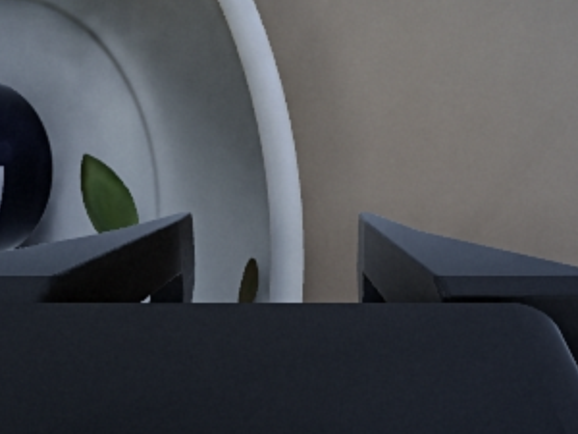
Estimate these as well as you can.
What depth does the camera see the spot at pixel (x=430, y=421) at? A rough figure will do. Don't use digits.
six centimetres
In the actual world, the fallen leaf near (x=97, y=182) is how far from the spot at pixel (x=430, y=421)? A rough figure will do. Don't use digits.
twenty-two centimetres
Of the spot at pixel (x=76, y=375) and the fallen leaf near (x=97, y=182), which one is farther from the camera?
the fallen leaf near (x=97, y=182)
